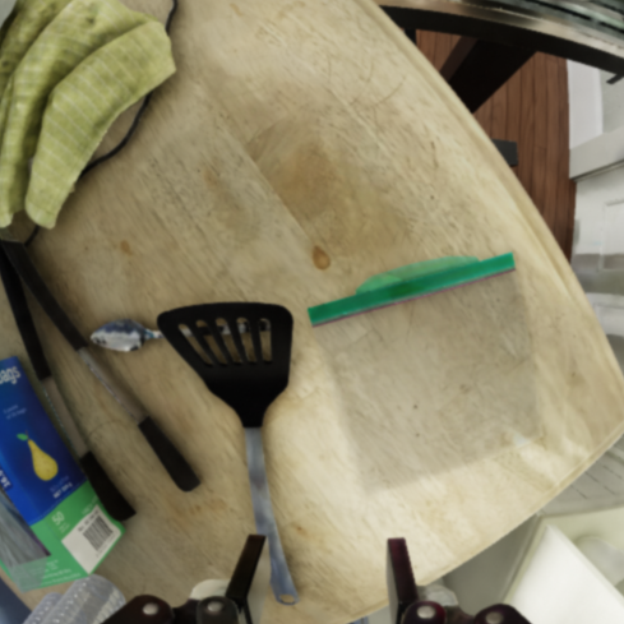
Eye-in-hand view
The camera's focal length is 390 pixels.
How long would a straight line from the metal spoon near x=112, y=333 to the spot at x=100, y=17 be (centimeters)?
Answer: 25.9 cm.
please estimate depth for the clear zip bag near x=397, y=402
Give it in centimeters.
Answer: 29.6 cm.
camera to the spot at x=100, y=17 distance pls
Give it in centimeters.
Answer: 21.9 cm.
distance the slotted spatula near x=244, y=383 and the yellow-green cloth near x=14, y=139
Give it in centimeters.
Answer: 27.6 cm.
